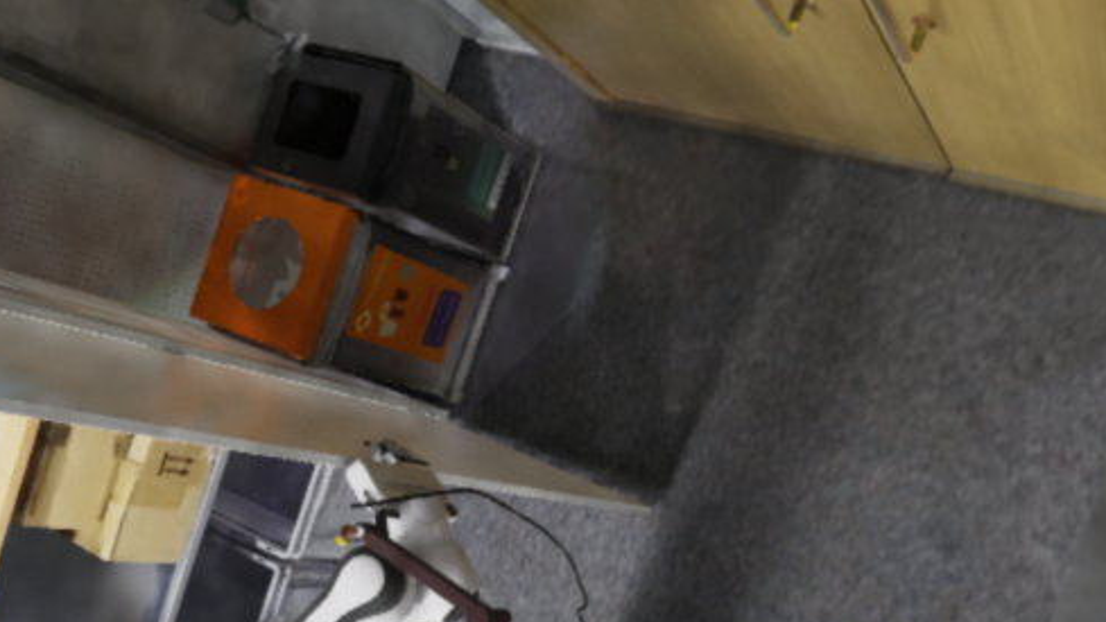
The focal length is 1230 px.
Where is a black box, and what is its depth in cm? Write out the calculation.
Location: (356, 173)
Edges: (307, 187), (347, 63)
Span in pixels = √((347 - 307)² + (187 - 63)²) = 130 px
True span ≈ 27.1 cm
Depth = focal length × true span / span in pixels = 1230 × 27.1 / 130 = 256.4 cm
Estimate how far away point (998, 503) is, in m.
2.53
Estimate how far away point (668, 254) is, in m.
2.93
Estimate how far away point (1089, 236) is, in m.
2.50
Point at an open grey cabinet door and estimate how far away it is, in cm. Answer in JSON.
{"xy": [116, 376], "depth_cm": 172.7}
